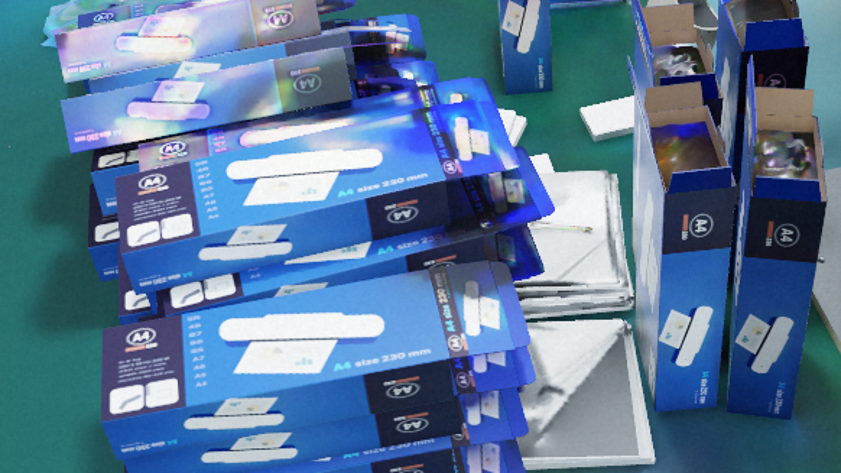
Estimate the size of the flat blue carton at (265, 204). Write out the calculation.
Actual size ≈ 44.2 cm
Edges: (120, 237), (512, 148)
Size in the image = √((512 − 120)² + (237 − 148)²) = 402 px
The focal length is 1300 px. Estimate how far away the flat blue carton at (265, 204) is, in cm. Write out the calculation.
Distance from the camera = focal length × actual size / size in the image = 1300 × 44.2 / 402 = 142.9 cm
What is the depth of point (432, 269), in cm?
140.6
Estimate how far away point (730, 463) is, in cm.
148.4
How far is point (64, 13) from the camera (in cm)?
229.4
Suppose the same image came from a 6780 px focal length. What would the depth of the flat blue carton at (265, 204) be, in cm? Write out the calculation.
Distance from the camera = focal length × actual size / size in the image = 6780 × 44.2 / 402 = 745.5 cm
